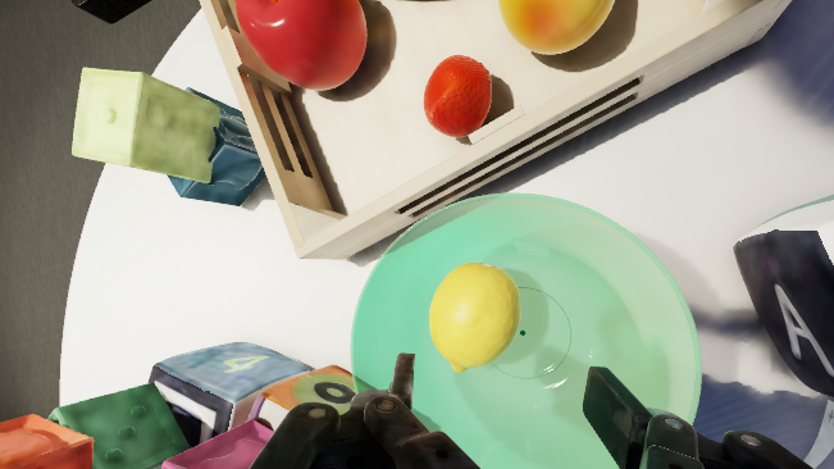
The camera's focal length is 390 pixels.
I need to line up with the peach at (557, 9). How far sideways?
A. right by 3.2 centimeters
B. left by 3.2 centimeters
A
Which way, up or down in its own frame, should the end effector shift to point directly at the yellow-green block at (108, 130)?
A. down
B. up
B
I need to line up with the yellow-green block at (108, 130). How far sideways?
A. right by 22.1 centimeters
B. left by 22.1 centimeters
B
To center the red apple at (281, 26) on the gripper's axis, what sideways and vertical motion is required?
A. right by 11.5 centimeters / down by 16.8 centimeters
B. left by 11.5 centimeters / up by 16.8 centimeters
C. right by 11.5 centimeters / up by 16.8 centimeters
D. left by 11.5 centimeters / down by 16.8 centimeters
B
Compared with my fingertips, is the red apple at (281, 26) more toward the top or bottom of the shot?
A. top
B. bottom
A
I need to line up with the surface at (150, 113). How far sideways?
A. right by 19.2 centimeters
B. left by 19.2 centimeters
B
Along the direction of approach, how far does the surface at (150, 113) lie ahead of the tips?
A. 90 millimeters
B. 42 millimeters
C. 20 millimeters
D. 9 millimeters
A
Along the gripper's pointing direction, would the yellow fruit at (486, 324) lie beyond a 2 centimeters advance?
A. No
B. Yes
B
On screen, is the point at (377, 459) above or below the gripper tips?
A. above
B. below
B
